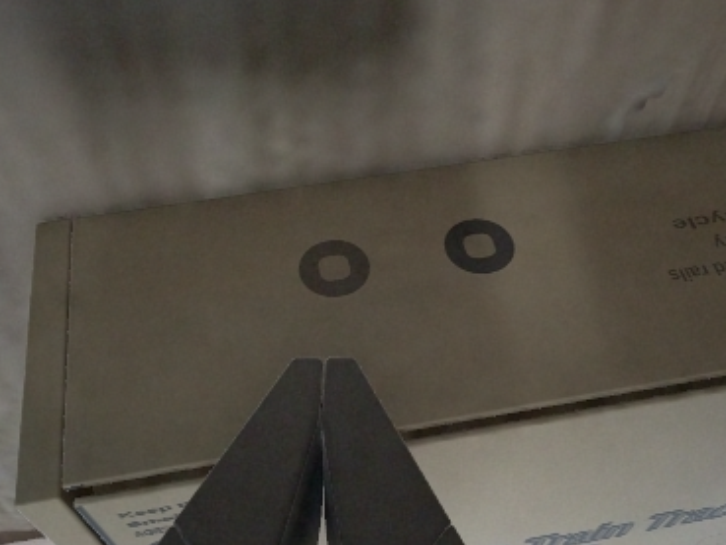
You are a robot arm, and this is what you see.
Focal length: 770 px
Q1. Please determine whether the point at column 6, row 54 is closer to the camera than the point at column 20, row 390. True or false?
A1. true

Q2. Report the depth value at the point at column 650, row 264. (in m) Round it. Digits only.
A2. 0.15

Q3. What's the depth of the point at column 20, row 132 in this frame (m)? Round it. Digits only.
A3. 0.14

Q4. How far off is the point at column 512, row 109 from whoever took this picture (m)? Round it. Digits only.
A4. 0.16

